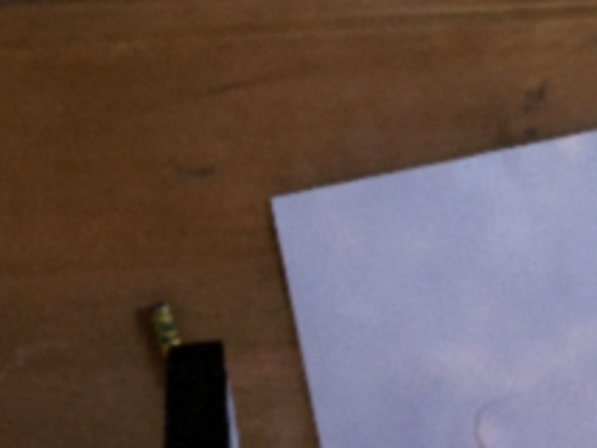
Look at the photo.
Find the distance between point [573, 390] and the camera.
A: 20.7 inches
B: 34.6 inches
A
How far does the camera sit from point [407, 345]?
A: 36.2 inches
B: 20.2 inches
B
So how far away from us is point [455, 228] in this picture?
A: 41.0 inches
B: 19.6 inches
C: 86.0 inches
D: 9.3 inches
B
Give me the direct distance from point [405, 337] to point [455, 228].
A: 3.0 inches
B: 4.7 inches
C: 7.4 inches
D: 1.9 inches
D
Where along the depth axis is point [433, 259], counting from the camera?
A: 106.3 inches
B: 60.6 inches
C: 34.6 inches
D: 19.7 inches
D
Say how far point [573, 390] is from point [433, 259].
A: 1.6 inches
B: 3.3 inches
B
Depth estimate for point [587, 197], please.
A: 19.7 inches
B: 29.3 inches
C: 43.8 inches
A
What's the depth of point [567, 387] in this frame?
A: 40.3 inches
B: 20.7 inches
B
